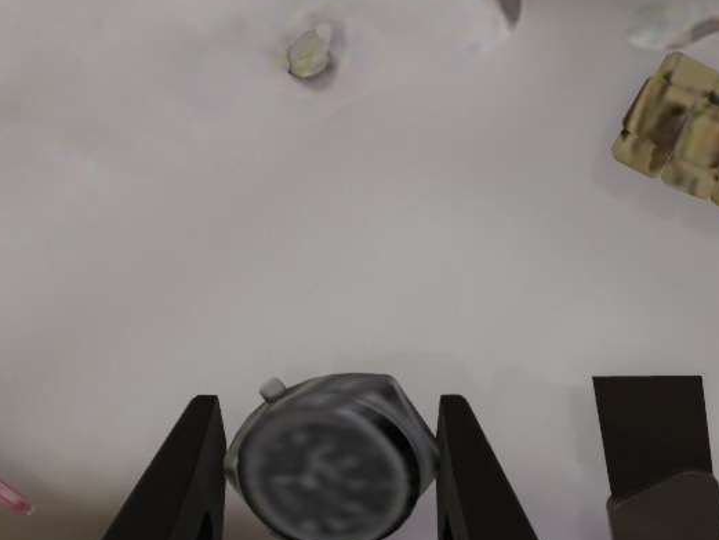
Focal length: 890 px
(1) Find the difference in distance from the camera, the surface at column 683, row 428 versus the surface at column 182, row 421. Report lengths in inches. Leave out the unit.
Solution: 1.0
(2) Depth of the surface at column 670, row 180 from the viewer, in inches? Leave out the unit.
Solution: 4.8
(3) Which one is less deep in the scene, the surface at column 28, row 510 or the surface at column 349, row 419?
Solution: surface at column 349, row 419
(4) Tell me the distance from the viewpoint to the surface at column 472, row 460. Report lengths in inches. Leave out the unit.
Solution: 4.2
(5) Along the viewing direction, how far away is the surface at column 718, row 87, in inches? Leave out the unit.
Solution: 4.7
